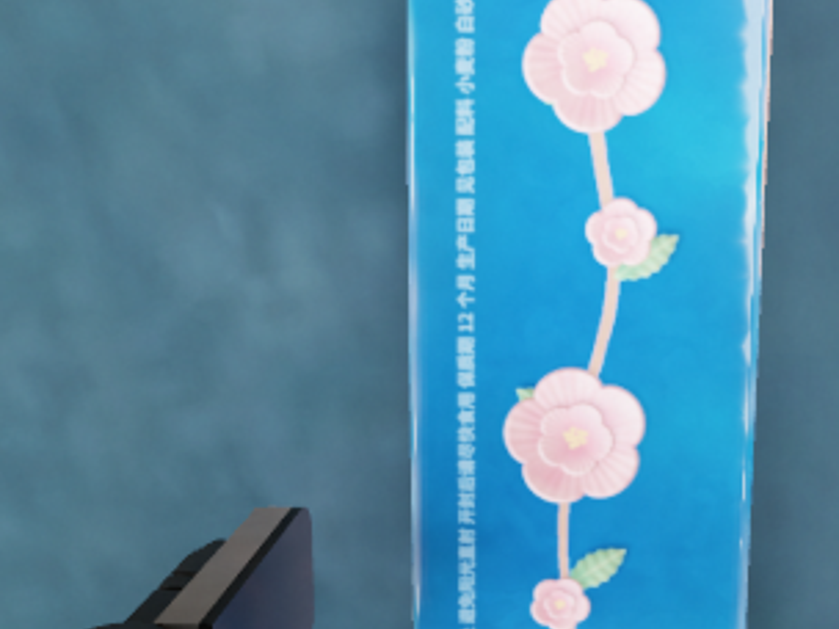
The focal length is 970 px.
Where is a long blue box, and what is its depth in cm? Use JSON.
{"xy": [594, 340], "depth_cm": 13.9}
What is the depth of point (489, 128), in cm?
13.5
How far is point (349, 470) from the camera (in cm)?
19.9
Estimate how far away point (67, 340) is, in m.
0.197
